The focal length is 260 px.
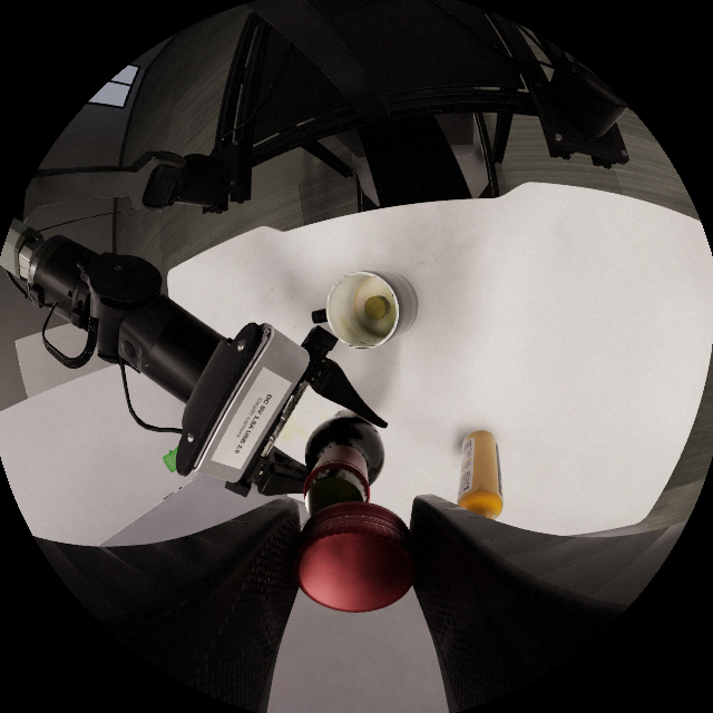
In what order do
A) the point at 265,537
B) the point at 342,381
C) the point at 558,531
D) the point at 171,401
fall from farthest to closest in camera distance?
the point at 171,401
the point at 558,531
the point at 342,381
the point at 265,537

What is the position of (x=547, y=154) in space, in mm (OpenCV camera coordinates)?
(803, -850, 609)

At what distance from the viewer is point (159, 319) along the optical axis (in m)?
0.127

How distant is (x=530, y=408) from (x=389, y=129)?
66.8 cm

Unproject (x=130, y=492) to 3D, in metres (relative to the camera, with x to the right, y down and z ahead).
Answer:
(-0.604, 0.365, 0.420)

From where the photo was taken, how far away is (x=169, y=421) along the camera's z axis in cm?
58.2

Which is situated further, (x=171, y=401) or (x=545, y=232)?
(x=171, y=401)

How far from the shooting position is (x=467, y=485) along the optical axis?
23.8cm

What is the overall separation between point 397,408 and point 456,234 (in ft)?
0.845

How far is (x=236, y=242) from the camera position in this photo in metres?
0.413

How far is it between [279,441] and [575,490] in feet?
1.933

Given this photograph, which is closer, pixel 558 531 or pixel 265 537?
pixel 265 537

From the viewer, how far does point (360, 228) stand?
1.056ft

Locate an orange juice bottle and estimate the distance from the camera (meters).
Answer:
(479,476), 0.239 meters

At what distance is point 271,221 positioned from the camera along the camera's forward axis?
1.206 m

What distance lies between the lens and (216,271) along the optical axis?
453 millimetres

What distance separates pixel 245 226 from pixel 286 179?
0.380 meters

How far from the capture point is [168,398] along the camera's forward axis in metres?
0.589
